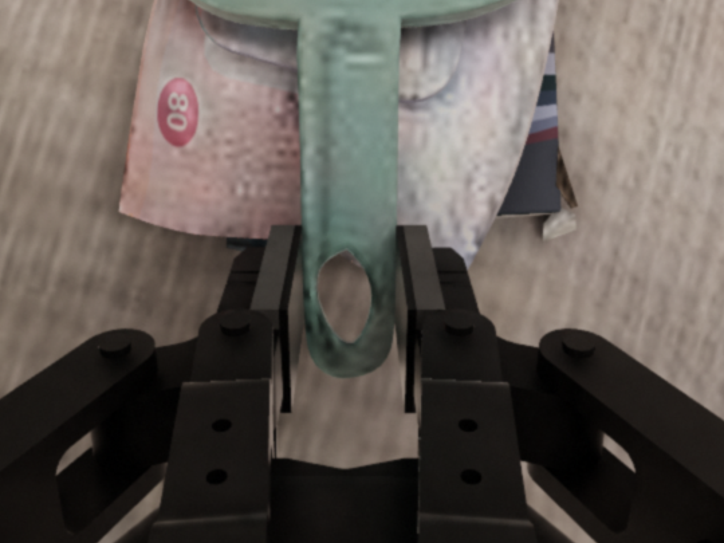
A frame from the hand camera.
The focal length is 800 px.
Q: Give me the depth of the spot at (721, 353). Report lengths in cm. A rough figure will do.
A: ~24 centimetres.
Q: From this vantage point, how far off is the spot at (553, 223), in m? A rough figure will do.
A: ~0.23 metres.
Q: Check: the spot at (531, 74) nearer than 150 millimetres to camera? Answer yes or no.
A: No.
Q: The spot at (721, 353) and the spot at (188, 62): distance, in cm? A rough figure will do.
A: ~17 centimetres.
